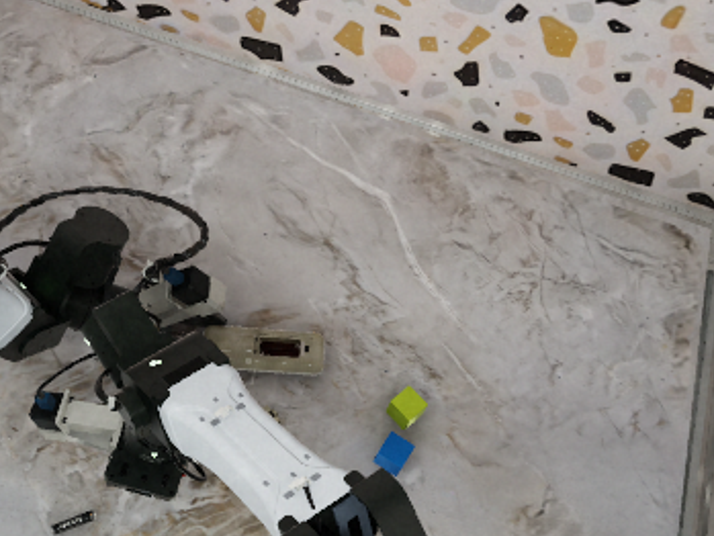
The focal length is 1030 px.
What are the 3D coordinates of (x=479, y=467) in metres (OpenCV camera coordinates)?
(0.132, 0.215, 1.116)

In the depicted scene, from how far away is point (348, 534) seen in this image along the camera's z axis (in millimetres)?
656

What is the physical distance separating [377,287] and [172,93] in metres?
0.362

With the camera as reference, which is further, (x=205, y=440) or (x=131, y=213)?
(x=131, y=213)

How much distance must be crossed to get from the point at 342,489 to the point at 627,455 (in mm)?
596

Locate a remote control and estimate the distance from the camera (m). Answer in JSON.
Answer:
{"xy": [287, 356], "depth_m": 1.117}

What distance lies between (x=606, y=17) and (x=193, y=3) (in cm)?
51.0

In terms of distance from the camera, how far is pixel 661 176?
4.377ft

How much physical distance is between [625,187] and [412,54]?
1.083ft

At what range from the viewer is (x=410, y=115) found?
1355 mm

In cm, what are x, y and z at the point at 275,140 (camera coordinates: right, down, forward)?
(-10.2, -15.9, 128.4)

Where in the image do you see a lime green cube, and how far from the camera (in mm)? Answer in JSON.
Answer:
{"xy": [399, 412], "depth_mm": 1102}

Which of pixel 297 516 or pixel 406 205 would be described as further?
pixel 406 205

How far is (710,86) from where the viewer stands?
119.1cm

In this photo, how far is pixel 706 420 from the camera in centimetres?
123.3

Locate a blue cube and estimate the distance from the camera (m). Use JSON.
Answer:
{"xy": [402, 451], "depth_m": 1.078}

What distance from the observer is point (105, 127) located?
1250mm

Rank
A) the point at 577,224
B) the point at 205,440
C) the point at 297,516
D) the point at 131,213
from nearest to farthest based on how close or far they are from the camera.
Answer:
the point at 297,516, the point at 205,440, the point at 131,213, the point at 577,224

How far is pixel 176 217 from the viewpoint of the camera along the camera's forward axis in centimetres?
120.5

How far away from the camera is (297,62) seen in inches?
52.98
